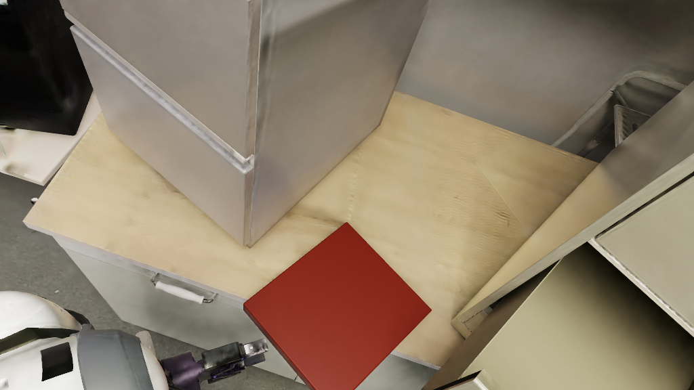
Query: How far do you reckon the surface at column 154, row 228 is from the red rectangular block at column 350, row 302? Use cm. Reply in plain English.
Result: roughly 41.1 centimeters
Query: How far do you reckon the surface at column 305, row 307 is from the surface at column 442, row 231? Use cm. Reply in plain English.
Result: roughly 36.4 centimeters
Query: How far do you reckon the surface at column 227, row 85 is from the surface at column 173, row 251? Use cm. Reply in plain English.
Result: roughly 48.4 centimeters
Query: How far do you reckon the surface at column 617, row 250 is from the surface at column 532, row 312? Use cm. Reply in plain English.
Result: roughly 32.1 centimeters
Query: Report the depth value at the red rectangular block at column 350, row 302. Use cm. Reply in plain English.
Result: About 91.4 centimeters from the camera.
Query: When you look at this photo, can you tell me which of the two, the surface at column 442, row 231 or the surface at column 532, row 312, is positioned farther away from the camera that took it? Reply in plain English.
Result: I'd go with the surface at column 442, row 231.
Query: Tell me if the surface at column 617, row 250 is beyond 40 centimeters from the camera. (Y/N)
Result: Y
